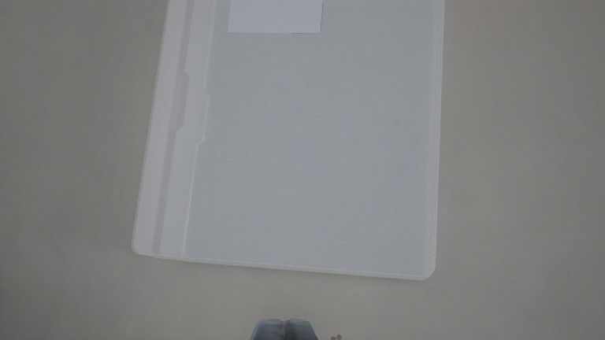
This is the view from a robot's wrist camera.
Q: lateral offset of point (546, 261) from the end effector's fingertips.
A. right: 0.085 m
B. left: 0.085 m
A. right: 0.085 m
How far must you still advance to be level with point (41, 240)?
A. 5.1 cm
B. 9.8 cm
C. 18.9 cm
B. 9.8 cm
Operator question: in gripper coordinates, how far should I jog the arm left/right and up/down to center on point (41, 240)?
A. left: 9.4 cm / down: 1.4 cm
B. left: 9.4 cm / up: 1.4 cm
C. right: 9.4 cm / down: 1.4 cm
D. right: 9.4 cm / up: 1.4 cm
A. left: 9.4 cm / down: 1.4 cm
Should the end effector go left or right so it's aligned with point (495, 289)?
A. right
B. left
A. right
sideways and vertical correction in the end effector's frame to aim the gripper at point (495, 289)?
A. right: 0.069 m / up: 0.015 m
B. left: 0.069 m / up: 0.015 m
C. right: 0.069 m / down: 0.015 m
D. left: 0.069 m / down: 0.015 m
C. right: 0.069 m / down: 0.015 m
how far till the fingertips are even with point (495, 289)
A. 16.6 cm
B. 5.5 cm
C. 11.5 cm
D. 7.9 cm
B. 5.5 cm
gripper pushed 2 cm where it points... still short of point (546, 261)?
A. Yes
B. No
A. Yes
